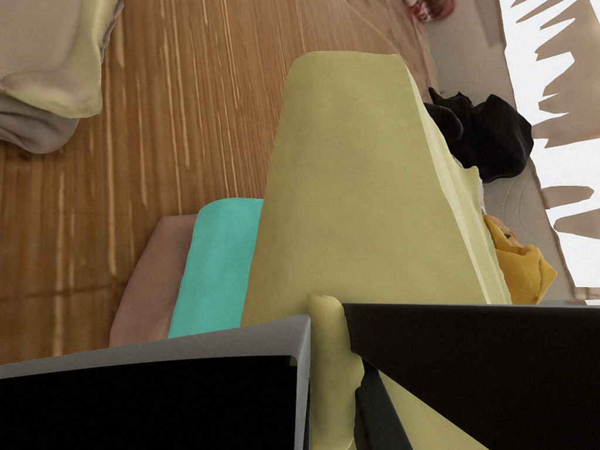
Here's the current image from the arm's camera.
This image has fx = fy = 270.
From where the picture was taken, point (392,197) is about 9.9 cm away.
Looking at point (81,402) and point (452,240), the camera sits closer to point (81,402).
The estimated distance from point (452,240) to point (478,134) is 112.4 cm.
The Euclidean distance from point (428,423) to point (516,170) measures 118.1 cm.
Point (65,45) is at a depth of 16.0 cm.
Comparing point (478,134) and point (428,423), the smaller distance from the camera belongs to point (428,423).
